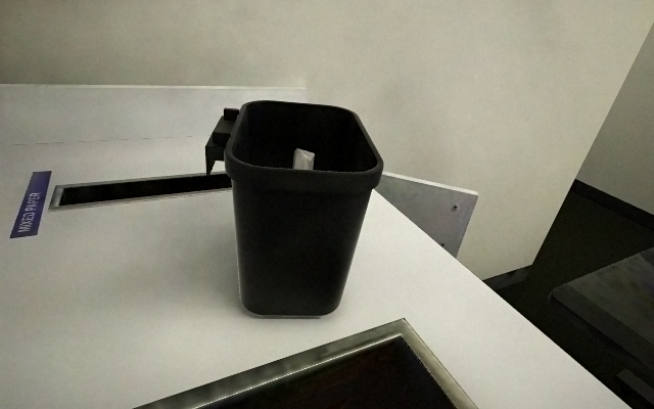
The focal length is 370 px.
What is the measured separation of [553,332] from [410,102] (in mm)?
1252

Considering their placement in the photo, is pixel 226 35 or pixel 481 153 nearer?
pixel 226 35

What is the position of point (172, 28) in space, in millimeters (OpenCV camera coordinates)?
(-275, -313, 650)

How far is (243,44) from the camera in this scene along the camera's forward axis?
2.349ft

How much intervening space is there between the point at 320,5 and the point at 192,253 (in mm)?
576

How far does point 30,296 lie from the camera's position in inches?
13.69

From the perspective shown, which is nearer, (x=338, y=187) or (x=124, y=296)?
(x=338, y=187)

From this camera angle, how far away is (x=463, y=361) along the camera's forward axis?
1.119ft

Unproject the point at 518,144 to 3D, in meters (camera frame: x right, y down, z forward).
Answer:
(0.666, -0.208, 1.274)

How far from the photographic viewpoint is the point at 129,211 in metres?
0.488

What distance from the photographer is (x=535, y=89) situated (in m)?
1.171

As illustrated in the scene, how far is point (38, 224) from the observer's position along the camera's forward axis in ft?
1.438

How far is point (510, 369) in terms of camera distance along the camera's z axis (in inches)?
13.36

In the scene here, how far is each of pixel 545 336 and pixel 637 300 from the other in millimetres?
333

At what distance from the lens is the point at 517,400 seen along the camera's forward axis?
313 millimetres

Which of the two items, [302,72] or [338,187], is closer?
[338,187]

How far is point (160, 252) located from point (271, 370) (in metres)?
0.205
